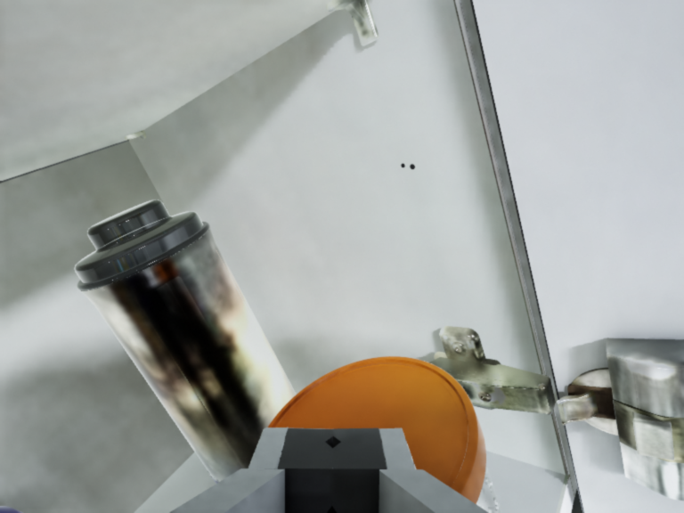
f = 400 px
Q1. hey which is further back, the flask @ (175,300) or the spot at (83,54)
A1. flask @ (175,300)

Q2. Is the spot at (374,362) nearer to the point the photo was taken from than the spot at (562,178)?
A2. No

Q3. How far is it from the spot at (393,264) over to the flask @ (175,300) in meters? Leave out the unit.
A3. 0.115

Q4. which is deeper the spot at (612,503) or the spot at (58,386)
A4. spot at (58,386)

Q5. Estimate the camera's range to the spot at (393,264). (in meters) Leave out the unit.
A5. 0.203

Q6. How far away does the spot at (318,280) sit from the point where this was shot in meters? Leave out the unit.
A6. 0.248

